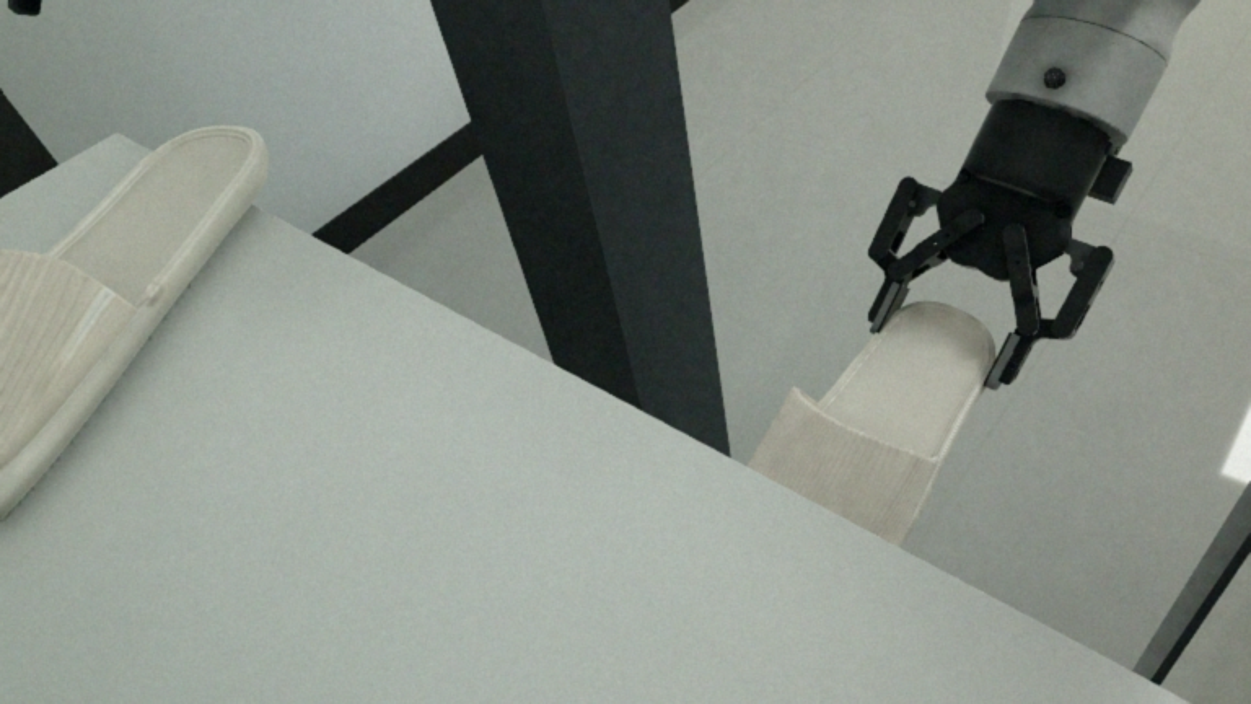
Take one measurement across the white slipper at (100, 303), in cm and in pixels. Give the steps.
Physical span ≈ 5.2 cm
Edge pixels: (33, 252), (146, 339)
Span in pixels = √((146 − 33)² + (339 − 252)²) = 143 px
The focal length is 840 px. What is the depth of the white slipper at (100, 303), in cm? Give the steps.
Distance from the camera = focal length × physical span / span in pixels = 840 × 5.2 / 143 = 30.5 cm
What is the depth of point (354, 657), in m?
0.22
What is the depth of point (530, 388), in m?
0.28
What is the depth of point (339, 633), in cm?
23.0
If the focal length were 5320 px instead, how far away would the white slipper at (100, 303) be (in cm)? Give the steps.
Distance from the camera = focal length × physical span / span in pixels = 5320 × 5.2 / 143 = 193.5 cm
